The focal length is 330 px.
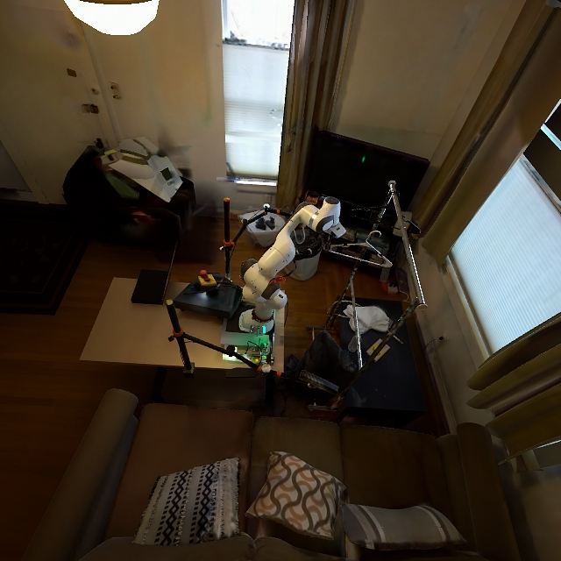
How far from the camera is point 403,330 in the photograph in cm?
259.6

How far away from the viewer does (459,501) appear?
73.35 inches

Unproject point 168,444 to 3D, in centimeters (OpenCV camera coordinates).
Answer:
(-66.3, 97.5, 194.3)

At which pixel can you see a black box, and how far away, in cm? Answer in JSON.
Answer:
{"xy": [232, 298], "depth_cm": 211.1}

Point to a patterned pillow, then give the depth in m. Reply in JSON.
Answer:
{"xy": [312, 514], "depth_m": 1.625}

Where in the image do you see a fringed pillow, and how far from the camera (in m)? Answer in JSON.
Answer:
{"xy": [181, 497], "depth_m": 1.626}

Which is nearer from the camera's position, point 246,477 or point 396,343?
point 246,477

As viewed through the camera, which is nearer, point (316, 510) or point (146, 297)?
point (316, 510)

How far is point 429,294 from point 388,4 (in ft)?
7.46

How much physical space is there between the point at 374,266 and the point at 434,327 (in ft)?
2.91

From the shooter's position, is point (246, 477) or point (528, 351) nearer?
point (528, 351)

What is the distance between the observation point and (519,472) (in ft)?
6.14

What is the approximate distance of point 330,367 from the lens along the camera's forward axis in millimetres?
2182

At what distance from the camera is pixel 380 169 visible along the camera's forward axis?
9.356ft

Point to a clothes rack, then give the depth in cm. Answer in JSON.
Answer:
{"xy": [413, 271], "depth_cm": 137.3}

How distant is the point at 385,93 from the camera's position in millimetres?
2729

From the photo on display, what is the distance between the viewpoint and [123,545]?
4.773ft

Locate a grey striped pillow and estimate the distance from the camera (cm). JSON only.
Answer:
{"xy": [394, 530], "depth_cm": 160.7}

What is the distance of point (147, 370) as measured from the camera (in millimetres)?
2652

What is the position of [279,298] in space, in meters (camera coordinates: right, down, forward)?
(-0.007, 0.100, 1.815)

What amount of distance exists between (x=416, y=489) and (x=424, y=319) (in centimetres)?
151.3

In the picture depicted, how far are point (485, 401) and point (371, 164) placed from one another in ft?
6.57
